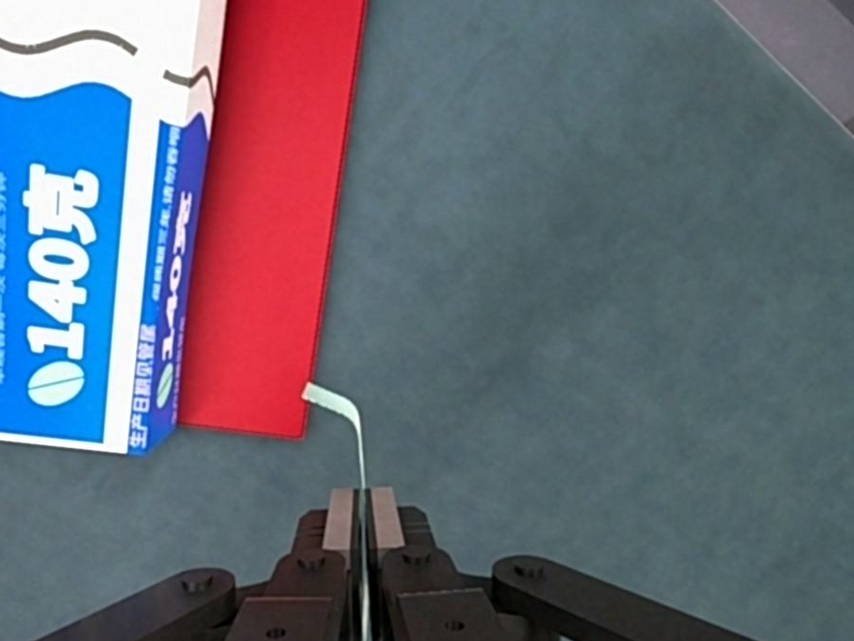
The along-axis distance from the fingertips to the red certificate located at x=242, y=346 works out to 9.7 cm.
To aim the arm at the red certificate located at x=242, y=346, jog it 4.3 cm to the left and 3.3 cm up.
